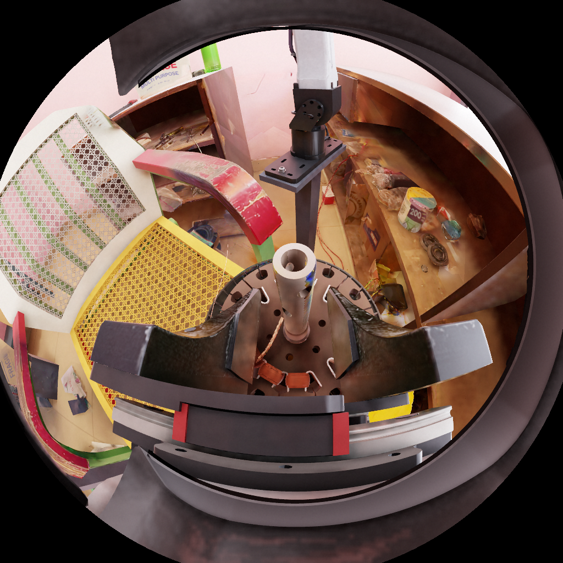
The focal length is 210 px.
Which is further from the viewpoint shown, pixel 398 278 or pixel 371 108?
pixel 398 278

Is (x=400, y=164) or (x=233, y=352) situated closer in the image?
(x=233, y=352)

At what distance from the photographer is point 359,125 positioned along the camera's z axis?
83.2 cm

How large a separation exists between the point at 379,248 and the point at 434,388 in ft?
1.838

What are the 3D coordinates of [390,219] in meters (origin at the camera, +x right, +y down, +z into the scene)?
(0.306, -0.173, 0.504)

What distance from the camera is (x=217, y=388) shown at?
0.072 m

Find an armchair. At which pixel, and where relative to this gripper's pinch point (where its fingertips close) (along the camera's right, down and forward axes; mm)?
(187, 169), offset (-138, -159, 89)

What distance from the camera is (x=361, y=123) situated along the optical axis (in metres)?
0.847

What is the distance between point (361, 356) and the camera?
7.6 cm

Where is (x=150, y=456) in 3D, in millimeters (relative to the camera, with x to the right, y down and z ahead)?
(-10, 13, 9)

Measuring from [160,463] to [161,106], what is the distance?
1494 millimetres

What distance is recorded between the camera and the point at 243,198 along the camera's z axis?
22.8 centimetres

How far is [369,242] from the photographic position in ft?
2.726

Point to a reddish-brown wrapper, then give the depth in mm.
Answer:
[474, 226], 449 mm

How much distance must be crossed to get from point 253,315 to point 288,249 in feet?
0.239

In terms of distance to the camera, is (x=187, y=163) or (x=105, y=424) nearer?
(x=187, y=163)

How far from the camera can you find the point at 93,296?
1.280ft

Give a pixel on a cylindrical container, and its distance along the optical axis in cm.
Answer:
[413, 222], 45.0 cm

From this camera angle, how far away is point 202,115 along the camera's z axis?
762mm

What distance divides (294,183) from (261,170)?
48.15 inches
